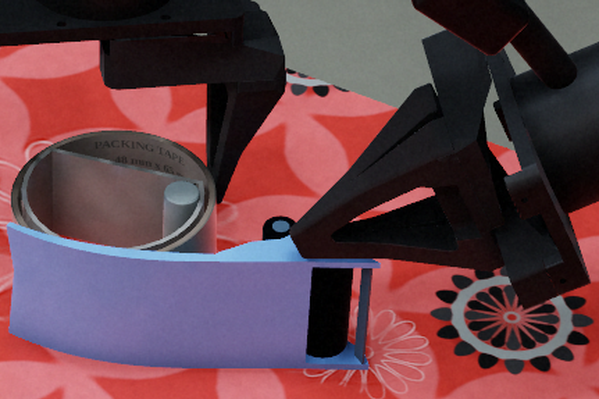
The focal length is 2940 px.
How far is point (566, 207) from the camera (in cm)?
111.4
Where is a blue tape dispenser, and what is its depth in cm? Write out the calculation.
Location: (141, 316)
Endpoints: (8, 239), (368, 319)
Apparent size = √((368 - 8)² + (319 - 239)²) = 369 px
Real size ≈ 14.6 cm
Distance from the camera = focal length · real size / apparent size = 2940 · 14.6 / 369 = 116.3 cm
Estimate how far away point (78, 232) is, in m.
1.225
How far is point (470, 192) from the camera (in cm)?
110.6
